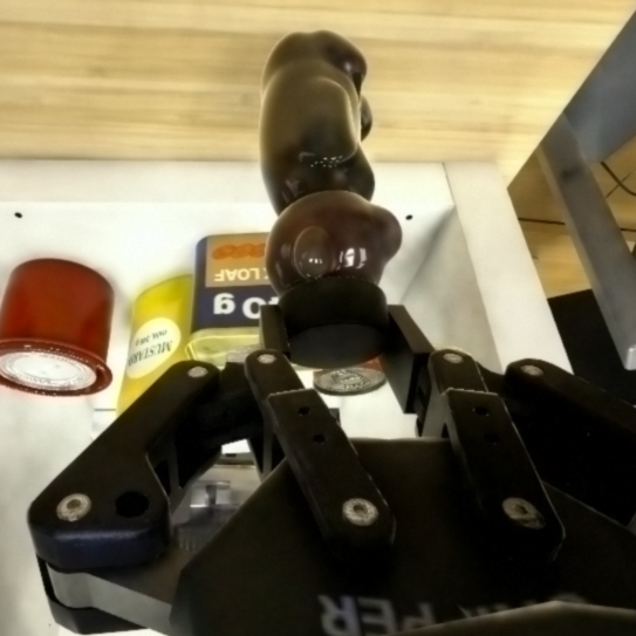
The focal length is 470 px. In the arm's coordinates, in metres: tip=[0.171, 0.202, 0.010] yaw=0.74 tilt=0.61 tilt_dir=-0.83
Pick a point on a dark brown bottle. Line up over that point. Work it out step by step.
Dark brown bottle: pixel (326, 178)
Where the gripper would land: (327, 313)
Error right in the picture ~ 0.000 m
Error up in the picture ~ 0.026 m
Picture right, in the arm's axes = (cos(yaw), sin(yaw)) = (cos(0.74), sin(0.74)) = (0.738, 0.674)
Picture up, in the arm's axes = (-sin(yaw), cos(yaw)) = (-0.674, 0.738)
Move = error right * picture right + error up * picture up = 0.000 * (0.738, 0.674) + 0.026 * (-0.674, 0.738) = (-0.018, 0.019) m
Goal = tip + move = (0.171, 0.202) + (-0.018, 0.019) = (0.153, 0.221) m
Length of the move = sqrt((-0.018)**2 + 0.019**2) = 0.026 m
Lined up already (within 0.02 m)? 0.026 >= 0.02, so no
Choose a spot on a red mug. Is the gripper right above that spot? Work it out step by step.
Red mug: pixel (68, 315)
Where the gripper would land: (327, 313)
Error right in the picture ~ -0.151 m
Error up in the picture ~ -0.130 m
Picture right, in the arm's axes = (cos(yaw), sin(yaw)) = (cos(0.74), sin(0.74)) = (0.738, 0.674)
Picture up, in the arm's axes = (-sin(yaw), cos(yaw)) = (-0.674, 0.738)
Move = error right * picture right + error up * picture up = -0.151 * (0.738, 0.674) + (-0.130) * (-0.674, 0.738) = (-0.024, -0.198) m
Goal = tip + move = (0.171, 0.202) + (-0.024, -0.198) = (0.147, 0.004) m
Length of the move = sqrt((-0.024)**2 + (-0.198)**2) = 0.199 m
Lined up (within 0.02 m)? 0.199 >= 0.02, so no
